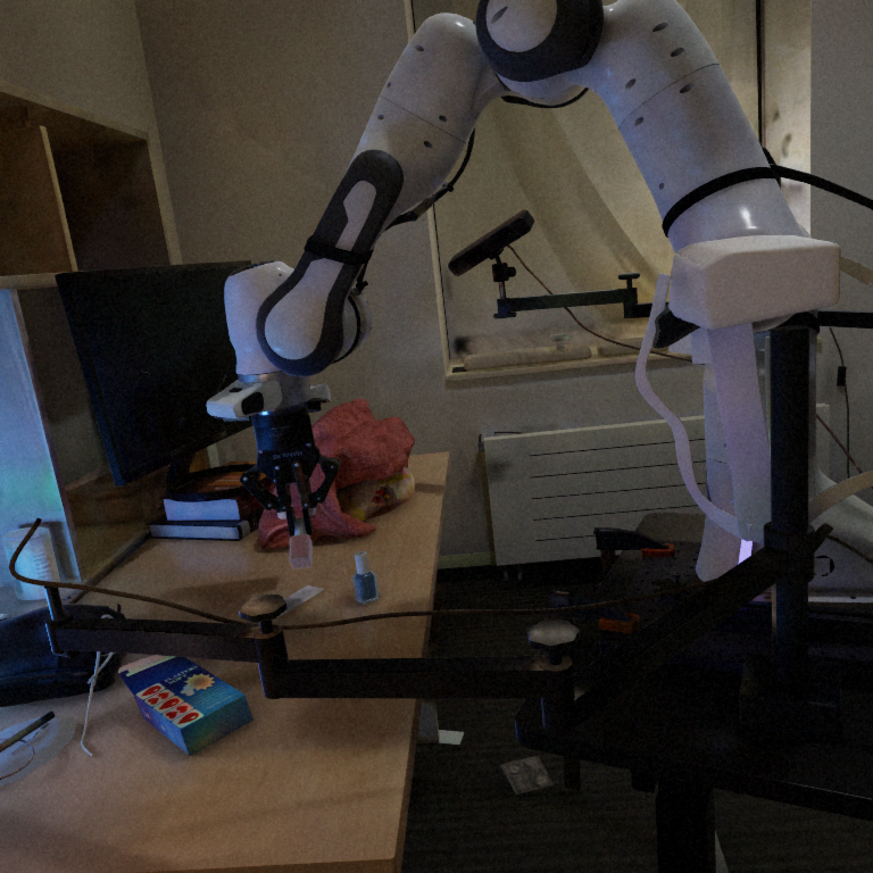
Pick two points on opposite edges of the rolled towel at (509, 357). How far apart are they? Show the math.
True size ≈ 44.2 cm
Opposite edges: (463, 362), (590, 350)
Apparent size = sqrt((590 - 463)^2 + (362 - 350)^2) = 128 px
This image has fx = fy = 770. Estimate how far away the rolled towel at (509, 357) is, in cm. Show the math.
Depth = focal length * true size / apparent size = 770 * 44.2 / 128 = 265.9 cm
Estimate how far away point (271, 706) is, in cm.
82.2
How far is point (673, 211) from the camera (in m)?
0.750
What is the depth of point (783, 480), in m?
0.635
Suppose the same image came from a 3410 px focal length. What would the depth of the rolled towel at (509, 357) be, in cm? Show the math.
Depth = focal length * true size / apparent size = 3410 * 44.2 / 128 = 1177.5 cm
